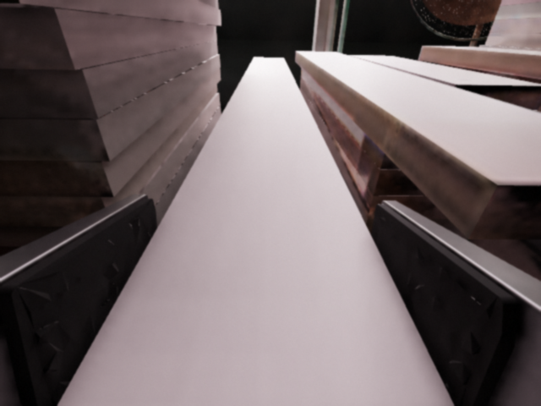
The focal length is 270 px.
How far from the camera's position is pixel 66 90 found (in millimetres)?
102

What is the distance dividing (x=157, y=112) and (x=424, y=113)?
0.497ft

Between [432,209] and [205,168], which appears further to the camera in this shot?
[432,209]

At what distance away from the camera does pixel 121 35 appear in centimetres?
12.6

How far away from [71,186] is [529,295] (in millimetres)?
154

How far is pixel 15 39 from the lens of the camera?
0.090 meters

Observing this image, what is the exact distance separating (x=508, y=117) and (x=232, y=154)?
0.424ft

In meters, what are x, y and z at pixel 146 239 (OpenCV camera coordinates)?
(-0.033, 0.010, 0.071)

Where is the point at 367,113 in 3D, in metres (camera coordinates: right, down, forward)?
(0.056, -0.051, 0.153)

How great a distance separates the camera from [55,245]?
0.044m

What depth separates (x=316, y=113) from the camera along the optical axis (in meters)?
0.344

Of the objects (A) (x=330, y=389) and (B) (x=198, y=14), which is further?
(B) (x=198, y=14)

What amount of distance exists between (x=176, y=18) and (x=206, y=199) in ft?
0.576

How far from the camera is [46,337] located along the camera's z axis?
0.128ft

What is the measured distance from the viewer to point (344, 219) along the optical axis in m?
0.082

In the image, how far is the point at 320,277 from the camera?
6.3 centimetres

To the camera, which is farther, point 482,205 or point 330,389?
point 482,205
